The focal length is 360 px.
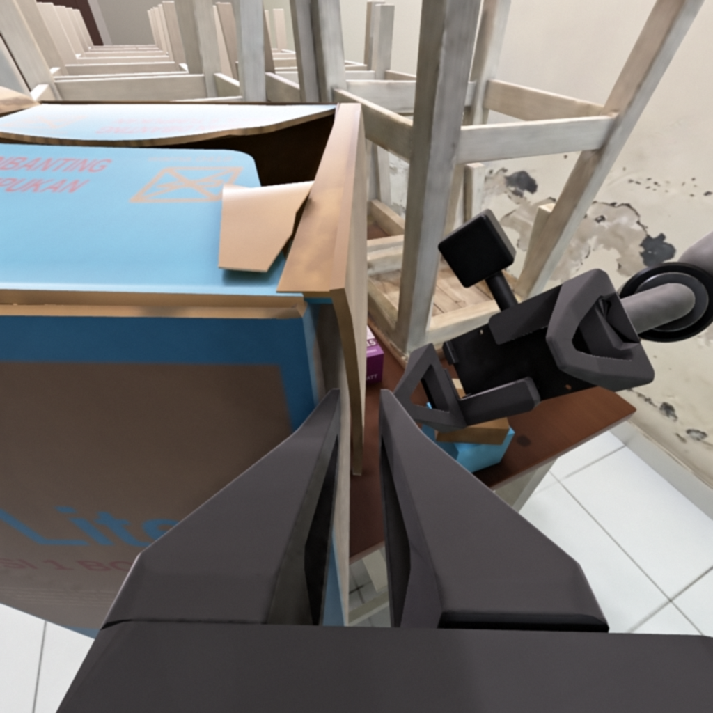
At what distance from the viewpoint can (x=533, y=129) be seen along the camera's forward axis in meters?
0.45

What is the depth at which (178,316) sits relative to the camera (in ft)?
0.27

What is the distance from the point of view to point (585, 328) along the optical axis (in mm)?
196

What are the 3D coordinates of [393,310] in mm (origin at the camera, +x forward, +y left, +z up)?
(692, -71, 88)

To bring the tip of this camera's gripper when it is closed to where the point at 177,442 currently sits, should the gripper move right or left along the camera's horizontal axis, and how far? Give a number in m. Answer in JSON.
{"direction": "left", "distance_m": 0.059}

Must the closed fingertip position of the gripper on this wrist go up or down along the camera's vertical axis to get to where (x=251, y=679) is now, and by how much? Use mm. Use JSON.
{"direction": "down", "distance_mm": 17}

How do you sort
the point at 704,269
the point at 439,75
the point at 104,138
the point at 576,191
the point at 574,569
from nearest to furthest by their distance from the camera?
the point at 574,569 < the point at 104,138 < the point at 704,269 < the point at 439,75 < the point at 576,191

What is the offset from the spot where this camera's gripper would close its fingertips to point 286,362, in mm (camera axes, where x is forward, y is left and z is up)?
(-29, 19, 14)

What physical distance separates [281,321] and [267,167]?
0.30 metres

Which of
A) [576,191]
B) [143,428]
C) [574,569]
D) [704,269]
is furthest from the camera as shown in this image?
[576,191]

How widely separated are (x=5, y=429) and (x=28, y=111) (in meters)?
0.28

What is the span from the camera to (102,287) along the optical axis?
8.7 centimetres

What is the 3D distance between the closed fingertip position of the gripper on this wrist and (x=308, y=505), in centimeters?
5.9

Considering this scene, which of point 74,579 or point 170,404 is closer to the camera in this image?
point 170,404

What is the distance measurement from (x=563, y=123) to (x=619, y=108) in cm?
9.9

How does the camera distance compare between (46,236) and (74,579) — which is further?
(74,579)

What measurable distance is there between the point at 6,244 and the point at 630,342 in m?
0.27

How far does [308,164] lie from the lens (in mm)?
321

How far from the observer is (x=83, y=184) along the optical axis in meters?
0.15

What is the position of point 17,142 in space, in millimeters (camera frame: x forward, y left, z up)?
(274, 259, 163)

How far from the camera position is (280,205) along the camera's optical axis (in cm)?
11.4

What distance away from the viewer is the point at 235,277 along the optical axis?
0.10 m

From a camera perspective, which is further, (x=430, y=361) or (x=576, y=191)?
(x=576, y=191)

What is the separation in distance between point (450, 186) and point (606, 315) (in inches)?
12.17

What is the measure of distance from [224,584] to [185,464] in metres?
0.09

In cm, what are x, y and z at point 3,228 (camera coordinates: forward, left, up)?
(12.3, 12.2, 4.4)

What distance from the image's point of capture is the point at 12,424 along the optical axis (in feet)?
0.36
